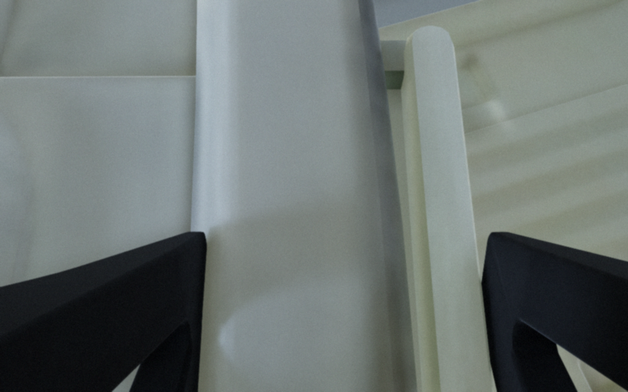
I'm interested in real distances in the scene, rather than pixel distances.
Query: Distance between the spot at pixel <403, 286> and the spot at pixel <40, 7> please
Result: 102 mm
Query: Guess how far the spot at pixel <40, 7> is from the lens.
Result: 130 mm
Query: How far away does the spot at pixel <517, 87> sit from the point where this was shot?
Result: 541 mm
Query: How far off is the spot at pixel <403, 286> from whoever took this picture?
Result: 85 mm
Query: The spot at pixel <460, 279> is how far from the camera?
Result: 87 mm
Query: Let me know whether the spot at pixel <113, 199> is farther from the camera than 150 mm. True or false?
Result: false
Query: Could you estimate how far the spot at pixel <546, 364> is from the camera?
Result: 75 mm
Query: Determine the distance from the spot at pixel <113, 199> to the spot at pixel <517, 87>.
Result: 504 mm
